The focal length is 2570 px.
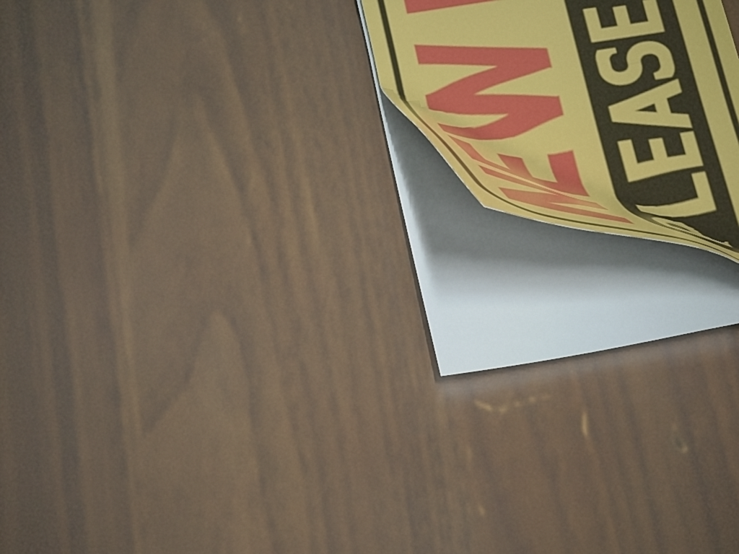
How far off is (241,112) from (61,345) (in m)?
0.09

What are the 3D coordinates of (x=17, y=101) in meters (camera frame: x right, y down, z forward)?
(-0.098, -0.049, 0.713)

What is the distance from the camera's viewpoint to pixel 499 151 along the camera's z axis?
0.69 meters

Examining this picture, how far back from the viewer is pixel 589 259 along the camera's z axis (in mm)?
676

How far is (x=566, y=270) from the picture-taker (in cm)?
67.4

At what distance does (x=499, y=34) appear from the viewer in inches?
28.12

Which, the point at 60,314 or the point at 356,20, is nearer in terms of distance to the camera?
the point at 60,314

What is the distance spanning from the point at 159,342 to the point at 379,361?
5.8cm

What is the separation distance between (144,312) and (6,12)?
0.11m

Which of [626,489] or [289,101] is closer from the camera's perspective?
[626,489]

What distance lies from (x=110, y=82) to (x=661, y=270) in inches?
6.43

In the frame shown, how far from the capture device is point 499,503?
2.109 ft

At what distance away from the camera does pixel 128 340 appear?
0.67 meters

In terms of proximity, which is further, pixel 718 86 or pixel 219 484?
pixel 718 86

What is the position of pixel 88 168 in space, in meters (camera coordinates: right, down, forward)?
(-0.077, -0.030, 0.700)

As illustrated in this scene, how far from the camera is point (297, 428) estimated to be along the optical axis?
2.152 ft

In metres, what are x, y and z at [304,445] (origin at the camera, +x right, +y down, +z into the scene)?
(-0.017, 0.043, 0.653)

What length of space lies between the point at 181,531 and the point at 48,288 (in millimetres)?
81

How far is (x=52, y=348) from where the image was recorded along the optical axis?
67.1 cm

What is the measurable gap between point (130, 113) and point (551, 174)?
0.388ft

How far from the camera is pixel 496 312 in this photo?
2.189 feet
